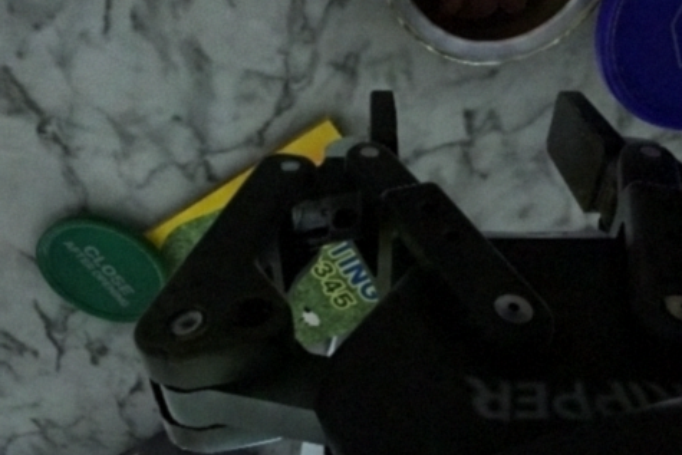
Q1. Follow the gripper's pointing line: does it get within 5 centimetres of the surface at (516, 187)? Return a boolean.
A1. false

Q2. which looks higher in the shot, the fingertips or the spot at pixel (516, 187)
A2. the fingertips

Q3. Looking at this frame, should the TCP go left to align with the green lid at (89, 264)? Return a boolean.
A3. true

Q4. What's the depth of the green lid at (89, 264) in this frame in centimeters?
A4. 32.8 centimetres

